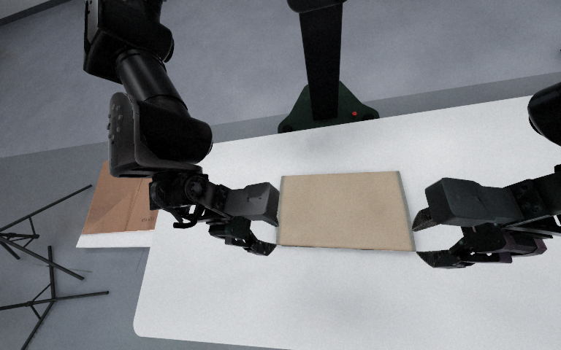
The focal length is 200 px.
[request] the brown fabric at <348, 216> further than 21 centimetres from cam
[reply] Yes.
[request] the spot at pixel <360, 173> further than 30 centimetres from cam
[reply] Yes.
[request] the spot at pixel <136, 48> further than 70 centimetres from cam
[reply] No.
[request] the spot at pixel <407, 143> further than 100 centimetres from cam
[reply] No.
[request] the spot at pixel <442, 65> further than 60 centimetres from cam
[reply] Yes.
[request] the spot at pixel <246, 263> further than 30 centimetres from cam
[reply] Yes.
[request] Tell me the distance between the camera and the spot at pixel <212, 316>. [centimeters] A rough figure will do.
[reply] 52
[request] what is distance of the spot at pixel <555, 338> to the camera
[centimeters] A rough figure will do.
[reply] 37
